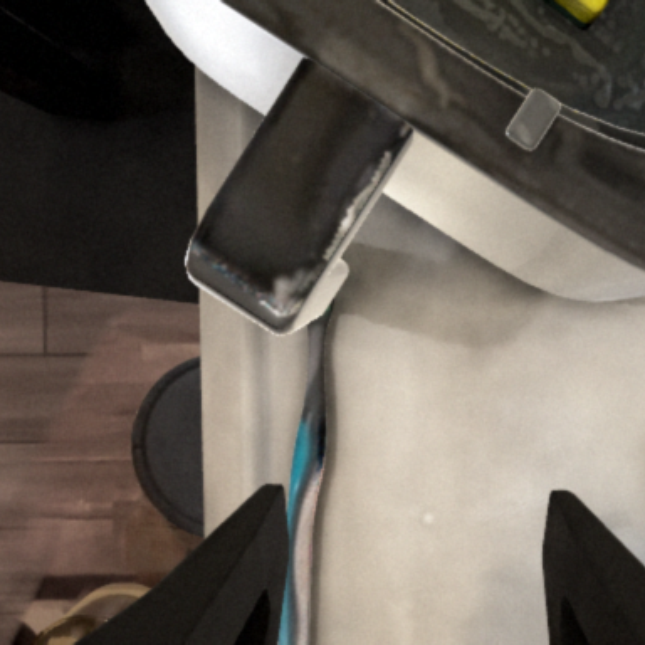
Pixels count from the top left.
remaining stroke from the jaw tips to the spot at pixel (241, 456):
16cm.
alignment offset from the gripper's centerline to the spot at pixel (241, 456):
8cm to the left / 12cm down.
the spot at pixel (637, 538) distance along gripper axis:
15cm.
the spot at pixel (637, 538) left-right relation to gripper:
Right.
